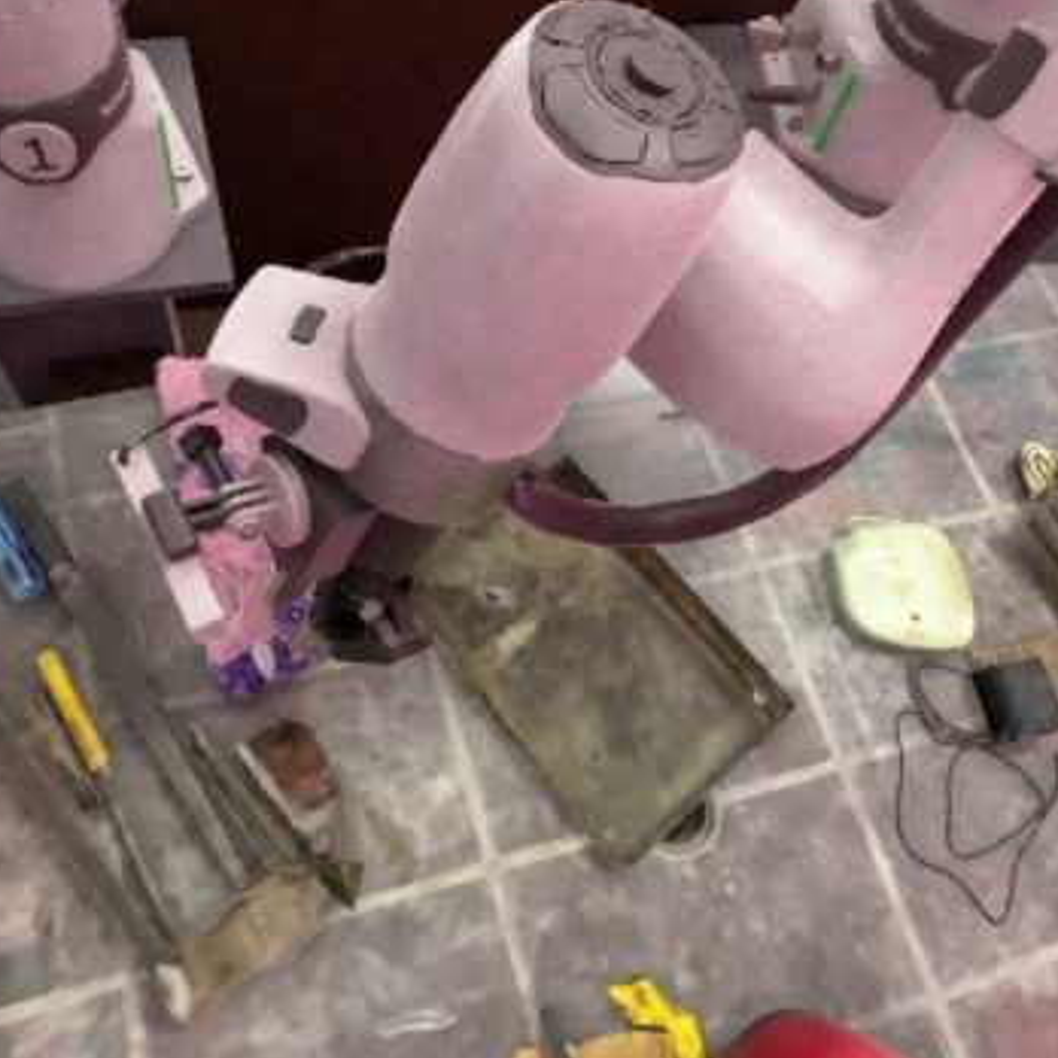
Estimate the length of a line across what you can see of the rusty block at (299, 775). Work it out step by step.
True size ≈ 7.6 cm
Edges: (264, 728), (346, 837)
Apparent size = sqrt((346 - 264)^2 + (837 - 728)^2) = 136 px
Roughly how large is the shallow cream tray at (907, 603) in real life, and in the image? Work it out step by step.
True size ≈ 9.3 cm
Edges: (836, 583), (966, 583)
Apparent size = 966 - 836 = 130 px
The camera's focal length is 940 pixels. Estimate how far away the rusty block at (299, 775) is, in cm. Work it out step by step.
Distance = focal length * true size / apparent size = 940 * 7.6 / 136 = 52.5 cm
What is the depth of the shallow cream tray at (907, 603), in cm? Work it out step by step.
Distance = focal length * true size / apparent size = 940 * 9.3 / 130 = 67.2 cm
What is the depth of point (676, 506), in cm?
50.1
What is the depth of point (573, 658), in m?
0.600
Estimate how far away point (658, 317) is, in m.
0.347
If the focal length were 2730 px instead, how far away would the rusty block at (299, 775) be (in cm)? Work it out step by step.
Distance = focal length * true size / apparent size = 2730 * 7.6 / 136 = 152.6 cm
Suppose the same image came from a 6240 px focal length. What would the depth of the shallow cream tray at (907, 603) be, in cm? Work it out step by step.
Distance = focal length * true size / apparent size = 6240 * 9.3 / 130 = 446.4 cm
